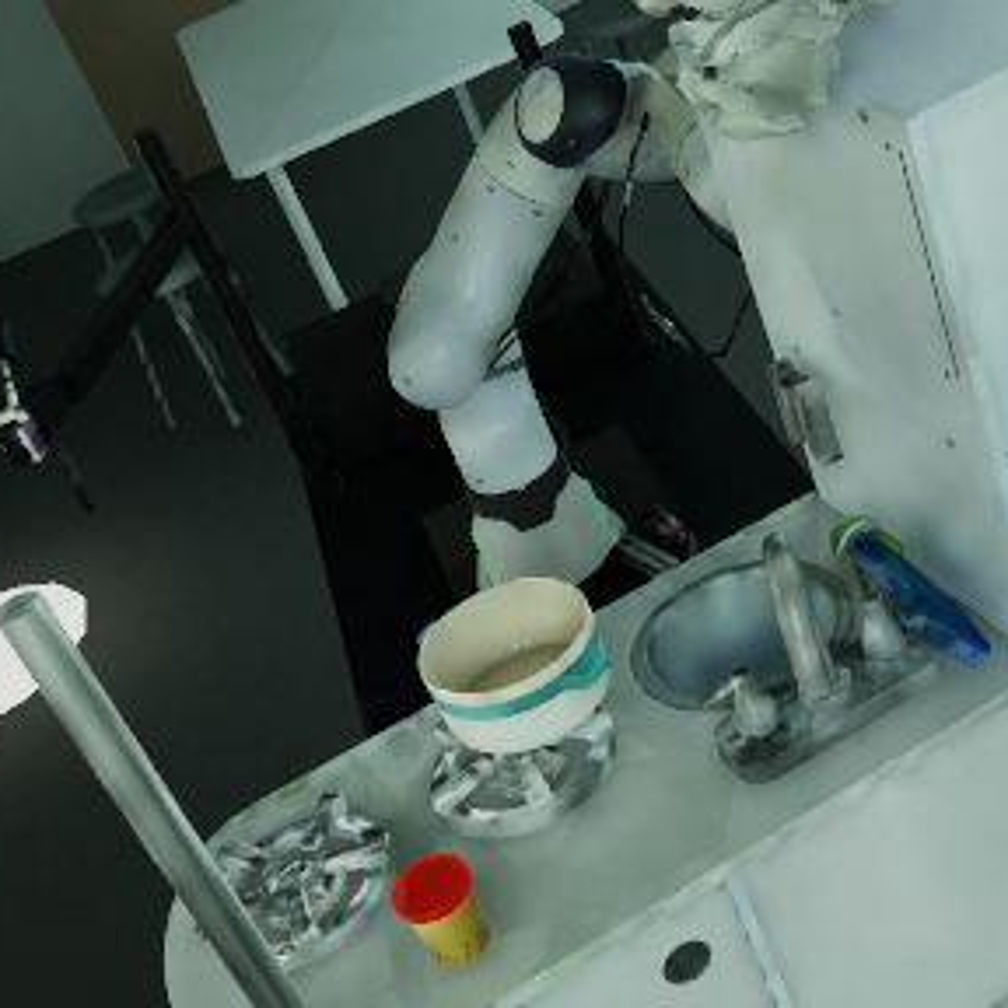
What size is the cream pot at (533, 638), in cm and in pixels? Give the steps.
Real size ~ 11.7 cm
Edge pixels: (437, 705), (594, 626)
Size in the image = sqrt((594 - 437)**2 + (705 - 626)**2) = 176 px
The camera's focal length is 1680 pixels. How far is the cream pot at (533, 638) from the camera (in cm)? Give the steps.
Depth = focal length * real size / size in the image = 1680 * 11.7 / 176 = 111.7 cm
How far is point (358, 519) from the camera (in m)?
2.32
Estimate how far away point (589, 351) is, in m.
2.48
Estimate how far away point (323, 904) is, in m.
1.10
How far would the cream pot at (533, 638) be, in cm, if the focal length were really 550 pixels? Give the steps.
Depth = focal length * real size / size in the image = 550 * 11.7 / 176 = 36.6 cm
